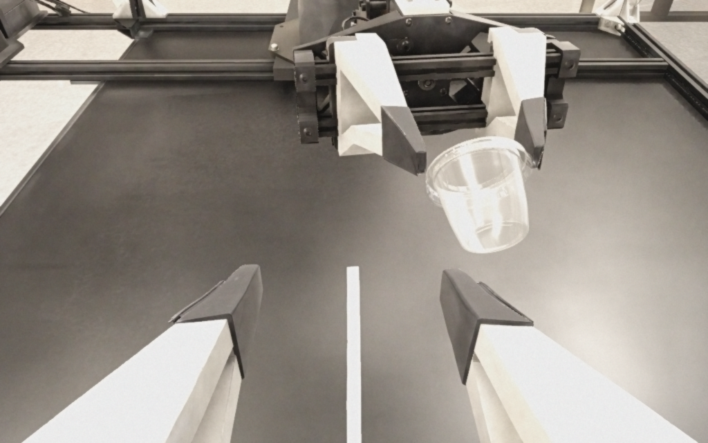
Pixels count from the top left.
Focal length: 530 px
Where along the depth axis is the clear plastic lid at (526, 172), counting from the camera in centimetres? 22.9cm
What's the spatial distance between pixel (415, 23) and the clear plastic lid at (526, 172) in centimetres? 11.1cm
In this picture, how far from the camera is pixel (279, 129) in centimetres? 59.0cm
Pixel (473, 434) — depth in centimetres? 32.0cm
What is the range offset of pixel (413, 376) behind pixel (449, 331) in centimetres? 21.3cm
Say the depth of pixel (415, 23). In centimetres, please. 28.5cm
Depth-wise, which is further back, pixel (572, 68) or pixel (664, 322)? Pixel (664, 322)
